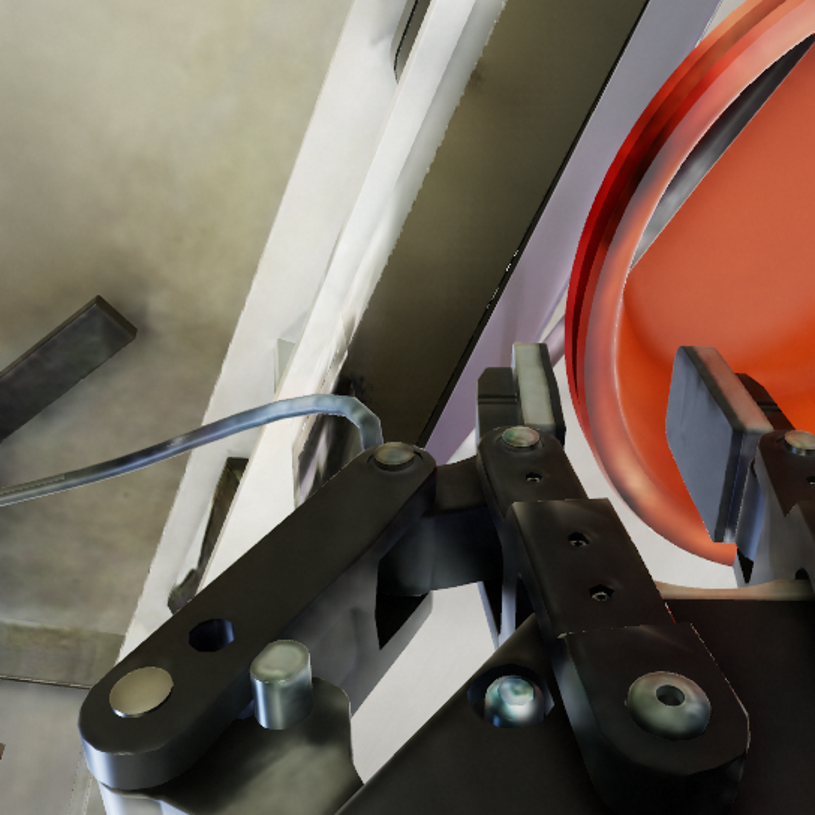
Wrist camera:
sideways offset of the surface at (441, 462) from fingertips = 0.035 metres to the left
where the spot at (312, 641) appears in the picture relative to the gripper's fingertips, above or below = Below
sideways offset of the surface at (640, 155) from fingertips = 0.008 metres to the right
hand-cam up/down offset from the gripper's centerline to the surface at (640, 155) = 0.042 metres up
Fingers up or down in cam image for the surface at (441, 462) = Down
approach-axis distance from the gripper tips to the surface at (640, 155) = 0.019 metres
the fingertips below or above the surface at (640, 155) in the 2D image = Below
